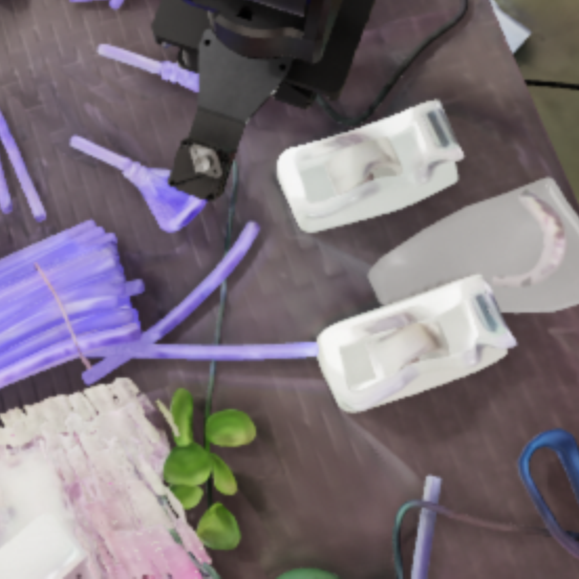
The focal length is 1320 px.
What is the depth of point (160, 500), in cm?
71.4
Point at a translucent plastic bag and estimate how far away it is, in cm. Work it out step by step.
Location: (523, 246)
Edge pixels: (467, 205), (506, 312)
Size in pixels = √((506 - 467)² + (312 - 205)²) = 114 px
True size ≈ 6.4 cm
Distance from the camera = focal length · true size / size in pixels = 1320 · 6.4 / 114 = 74.1 cm
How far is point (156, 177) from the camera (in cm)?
77.6
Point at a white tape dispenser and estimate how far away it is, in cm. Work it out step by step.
Location: (429, 162)
Edge pixels: (287, 198), (457, 140)
Size in pixels = √((457 - 287)² + (198 - 140)²) = 180 px
True size ≈ 9.9 cm
Distance from the camera = focal length · true size / size in pixels = 1320 · 9.9 / 180 = 72.6 cm
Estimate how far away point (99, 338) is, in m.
0.73
